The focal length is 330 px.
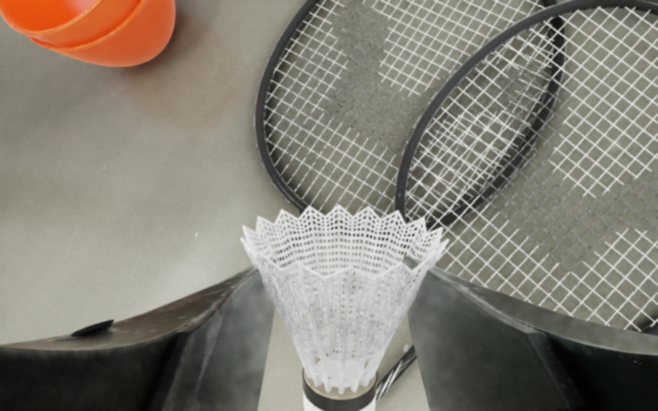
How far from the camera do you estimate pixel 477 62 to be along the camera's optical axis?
0.724 ft

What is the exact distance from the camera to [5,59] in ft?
1.029

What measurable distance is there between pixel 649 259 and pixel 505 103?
13.2cm

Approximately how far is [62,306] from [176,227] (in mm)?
111

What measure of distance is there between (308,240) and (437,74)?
18.5 centimetres

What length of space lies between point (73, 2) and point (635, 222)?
44.5cm

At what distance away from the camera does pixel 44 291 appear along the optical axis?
266mm

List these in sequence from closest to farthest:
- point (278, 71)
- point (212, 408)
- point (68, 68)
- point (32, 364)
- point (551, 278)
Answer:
1. point (32, 364)
2. point (212, 408)
3. point (551, 278)
4. point (278, 71)
5. point (68, 68)

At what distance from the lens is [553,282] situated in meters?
0.214

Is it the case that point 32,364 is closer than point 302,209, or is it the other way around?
point 32,364

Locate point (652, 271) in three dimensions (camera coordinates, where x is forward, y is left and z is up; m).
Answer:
(0.199, -0.196, -0.040)

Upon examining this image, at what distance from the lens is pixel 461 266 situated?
22.4cm

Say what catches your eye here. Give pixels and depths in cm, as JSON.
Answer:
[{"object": "orange bowl", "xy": [158, 28], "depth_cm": 24.7}, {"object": "white shuttlecock", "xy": [326, 389], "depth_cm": 11.0}]

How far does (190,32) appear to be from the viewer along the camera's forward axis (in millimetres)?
288

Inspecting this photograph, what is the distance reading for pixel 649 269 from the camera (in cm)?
20.7

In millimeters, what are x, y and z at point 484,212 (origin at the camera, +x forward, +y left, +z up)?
(227, -107, -5)

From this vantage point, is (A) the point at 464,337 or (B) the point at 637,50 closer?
(A) the point at 464,337

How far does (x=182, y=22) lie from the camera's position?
0.291 metres
